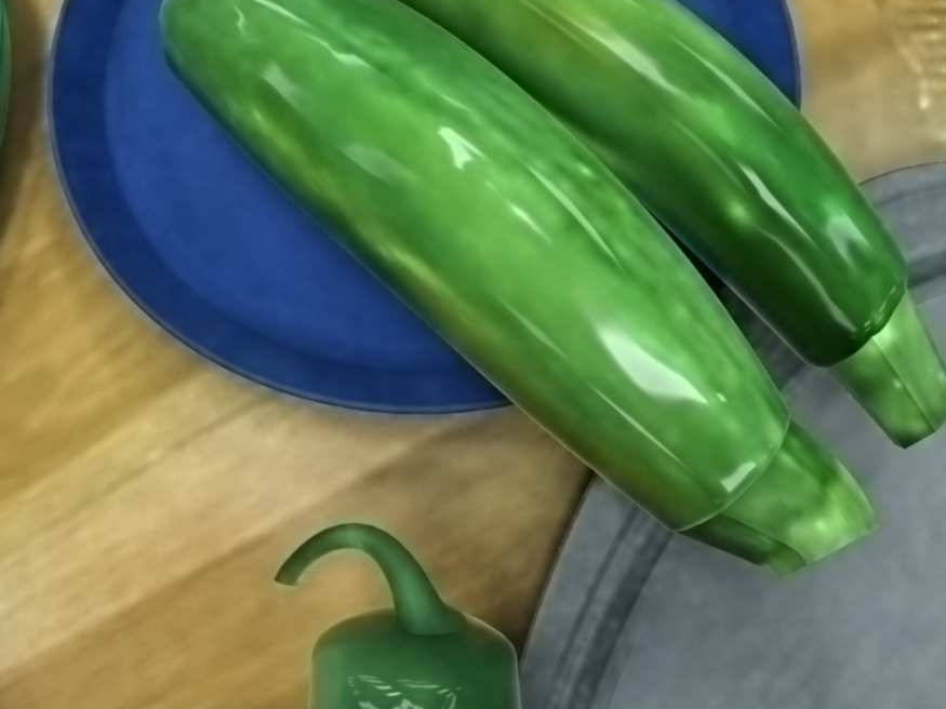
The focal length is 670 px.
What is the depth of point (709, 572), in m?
0.149
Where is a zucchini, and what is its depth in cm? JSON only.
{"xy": [791, 266], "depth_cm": 10.2}
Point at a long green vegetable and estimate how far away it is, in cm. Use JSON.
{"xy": [417, 97], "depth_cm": 9.9}
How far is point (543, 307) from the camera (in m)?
0.096
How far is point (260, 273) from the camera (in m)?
0.150
